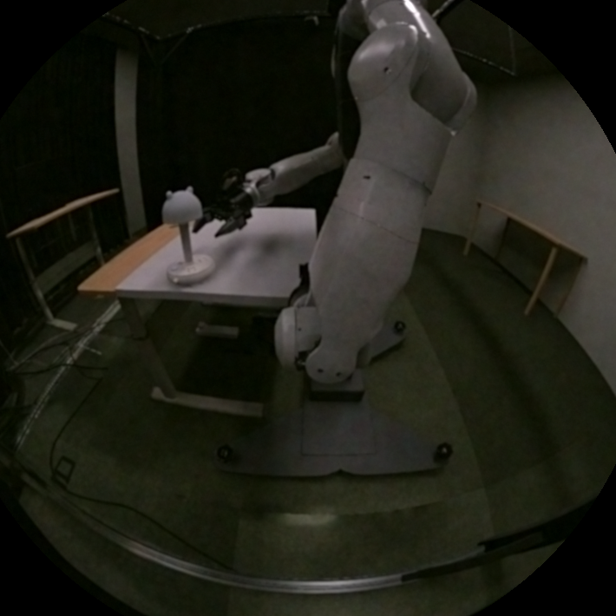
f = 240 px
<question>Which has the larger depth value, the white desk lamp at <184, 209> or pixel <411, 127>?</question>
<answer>white desk lamp at <184, 209></answer>
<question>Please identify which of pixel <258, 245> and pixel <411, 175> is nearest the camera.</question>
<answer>pixel <411, 175></answer>
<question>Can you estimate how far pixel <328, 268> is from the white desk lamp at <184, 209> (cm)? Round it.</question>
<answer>37</answer>
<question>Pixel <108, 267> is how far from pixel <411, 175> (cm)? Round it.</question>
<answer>86</answer>
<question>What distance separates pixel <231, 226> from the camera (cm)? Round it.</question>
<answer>52</answer>
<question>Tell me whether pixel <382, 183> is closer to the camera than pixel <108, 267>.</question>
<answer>yes</answer>
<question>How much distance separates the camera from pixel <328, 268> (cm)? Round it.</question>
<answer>20</answer>
